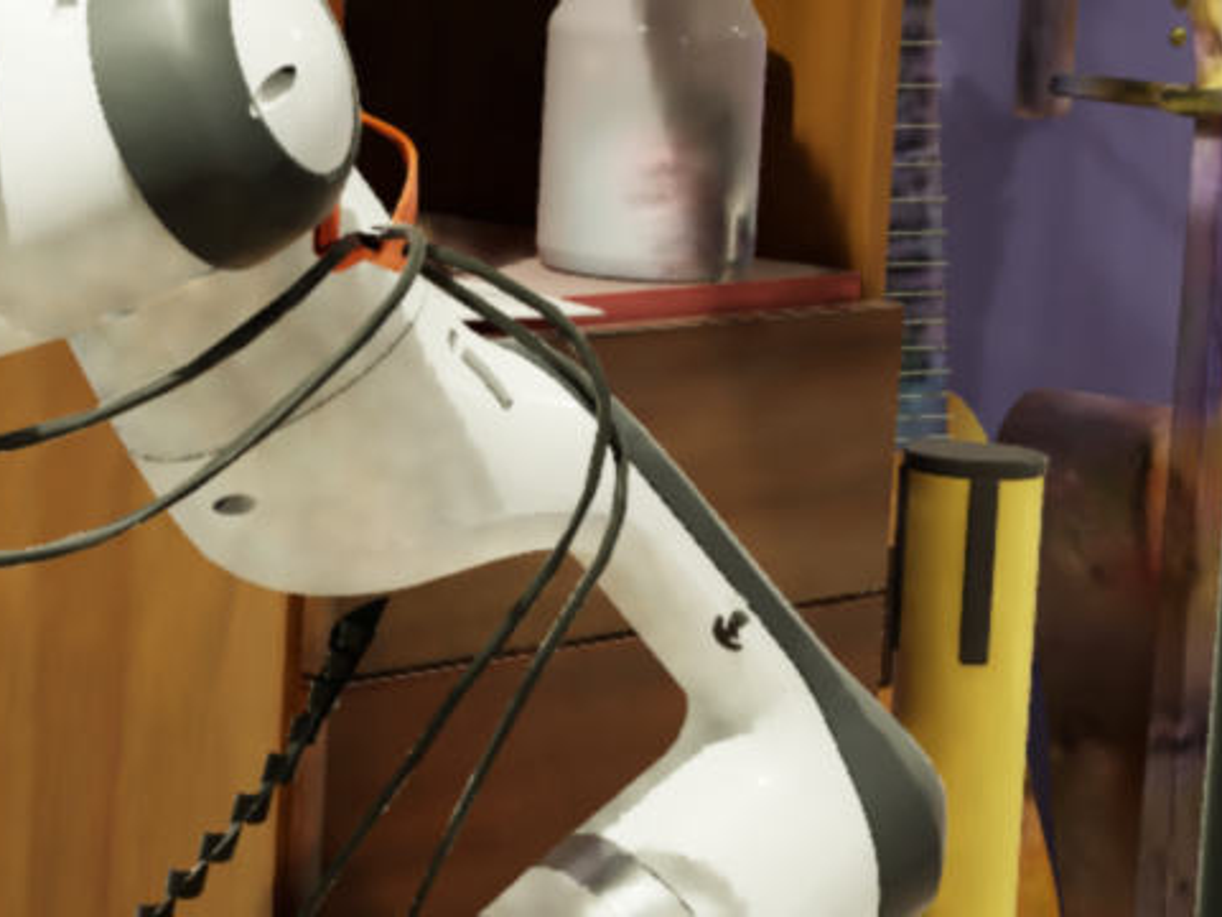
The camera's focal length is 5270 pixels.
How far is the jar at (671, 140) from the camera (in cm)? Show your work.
Real size ≈ 8.8 cm
Edges: (542, 133), (761, 145)
Size in the image = √((761 − 542)² + (145 − 133)²) = 219 px
Distance = focal length × real size ÷ size in the image = 5270 × 8.8 ÷ 219 = 211.8 cm
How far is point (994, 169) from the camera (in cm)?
297.1
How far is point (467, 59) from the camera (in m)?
2.302
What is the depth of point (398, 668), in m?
1.965
